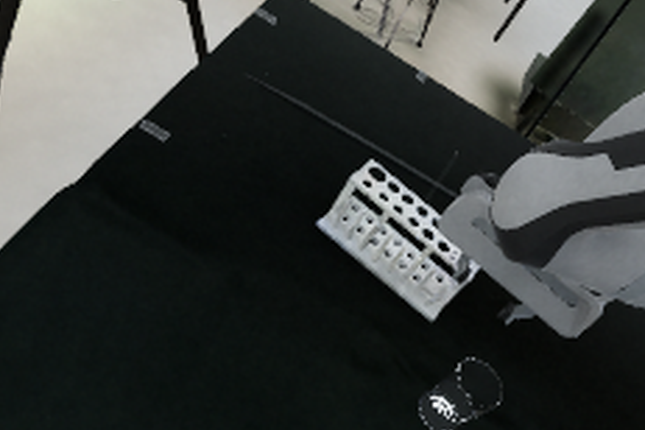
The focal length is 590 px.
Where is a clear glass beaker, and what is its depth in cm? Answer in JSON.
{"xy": [470, 383], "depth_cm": 77.7}
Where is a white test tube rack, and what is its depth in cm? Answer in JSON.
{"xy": [417, 288], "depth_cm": 87.7}
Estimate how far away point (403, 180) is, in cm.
105.0
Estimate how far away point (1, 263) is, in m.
0.65
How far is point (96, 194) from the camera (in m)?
0.75
